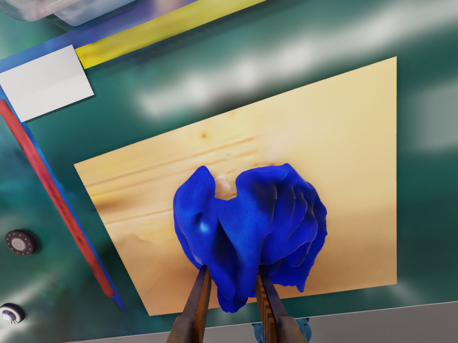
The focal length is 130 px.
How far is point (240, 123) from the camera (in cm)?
13.6
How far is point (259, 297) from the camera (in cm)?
7.7
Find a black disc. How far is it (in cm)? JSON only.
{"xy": [27, 244], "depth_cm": 18.7}
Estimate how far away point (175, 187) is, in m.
0.157
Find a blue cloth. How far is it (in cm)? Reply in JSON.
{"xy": [217, 232], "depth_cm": 10.6}
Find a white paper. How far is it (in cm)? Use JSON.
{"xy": [38, 79], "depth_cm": 14.2}
